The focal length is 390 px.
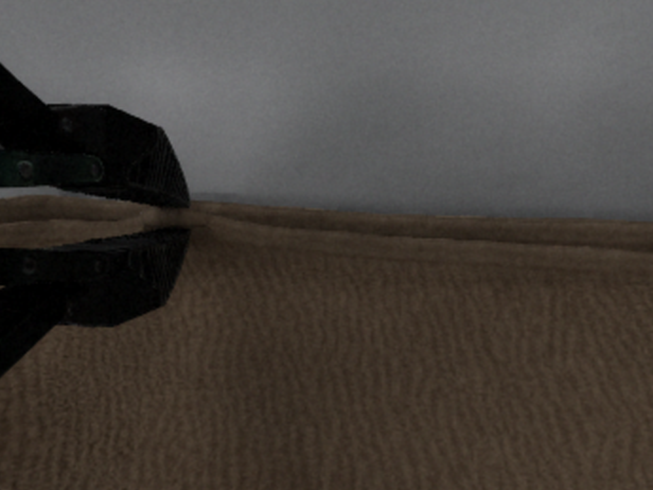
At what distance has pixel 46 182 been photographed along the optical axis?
9.6 cm

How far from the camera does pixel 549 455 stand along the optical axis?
7.24 inches

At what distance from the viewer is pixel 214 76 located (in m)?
0.268

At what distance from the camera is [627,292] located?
204 millimetres

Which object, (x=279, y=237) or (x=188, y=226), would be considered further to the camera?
(x=279, y=237)

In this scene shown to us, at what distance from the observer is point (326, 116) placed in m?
0.254

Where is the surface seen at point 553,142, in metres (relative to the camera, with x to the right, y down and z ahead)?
(0.139, -0.062, 0.238)

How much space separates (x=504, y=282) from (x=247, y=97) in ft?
0.650

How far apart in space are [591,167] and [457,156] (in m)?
0.078

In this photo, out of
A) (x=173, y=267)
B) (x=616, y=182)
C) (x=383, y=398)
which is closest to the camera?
(x=173, y=267)

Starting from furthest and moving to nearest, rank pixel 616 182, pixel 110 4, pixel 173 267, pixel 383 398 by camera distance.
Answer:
pixel 110 4 > pixel 616 182 > pixel 383 398 > pixel 173 267

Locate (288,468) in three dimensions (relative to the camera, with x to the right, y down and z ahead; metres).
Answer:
(-0.019, 0.111, 0.192)

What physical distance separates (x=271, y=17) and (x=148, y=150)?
18.6 cm

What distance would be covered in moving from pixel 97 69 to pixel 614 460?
1.265ft

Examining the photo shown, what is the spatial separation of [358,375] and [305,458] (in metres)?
0.049

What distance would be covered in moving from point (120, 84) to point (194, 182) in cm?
9.7

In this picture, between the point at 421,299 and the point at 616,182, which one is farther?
the point at 616,182

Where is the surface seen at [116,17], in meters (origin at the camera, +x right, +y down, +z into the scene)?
(-0.154, -0.167, 0.288)

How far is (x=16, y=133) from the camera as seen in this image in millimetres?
94

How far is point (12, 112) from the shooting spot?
0.307ft

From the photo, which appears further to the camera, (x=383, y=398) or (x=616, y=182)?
(x=616, y=182)

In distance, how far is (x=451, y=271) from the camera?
0.685 feet

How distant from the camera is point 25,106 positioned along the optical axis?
95mm
